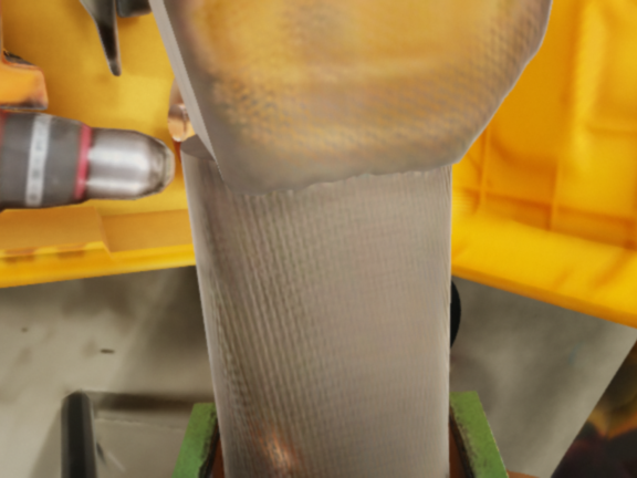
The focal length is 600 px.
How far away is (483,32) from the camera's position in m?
0.082

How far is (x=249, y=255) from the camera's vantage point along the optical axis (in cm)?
9.3

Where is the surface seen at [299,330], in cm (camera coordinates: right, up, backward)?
(-0.3, -1.4, -9.4)

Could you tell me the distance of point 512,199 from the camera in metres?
0.312

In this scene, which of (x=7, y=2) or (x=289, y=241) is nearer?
(x=289, y=241)

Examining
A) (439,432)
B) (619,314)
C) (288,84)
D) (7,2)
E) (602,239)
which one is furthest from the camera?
(7,2)

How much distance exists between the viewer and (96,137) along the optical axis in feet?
1.021

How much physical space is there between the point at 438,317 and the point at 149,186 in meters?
0.251

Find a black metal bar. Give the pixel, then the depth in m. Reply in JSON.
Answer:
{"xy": [73, 432], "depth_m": 1.105}

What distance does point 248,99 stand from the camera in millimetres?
76

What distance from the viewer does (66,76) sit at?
33.6 centimetres

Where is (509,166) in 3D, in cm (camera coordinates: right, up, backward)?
(9.9, 3.7, -30.9)

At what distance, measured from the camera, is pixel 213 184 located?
3.63 inches

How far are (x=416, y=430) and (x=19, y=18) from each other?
314mm

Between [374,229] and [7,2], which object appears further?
[7,2]

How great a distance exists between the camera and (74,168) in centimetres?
30.1

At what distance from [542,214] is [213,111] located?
0.256m
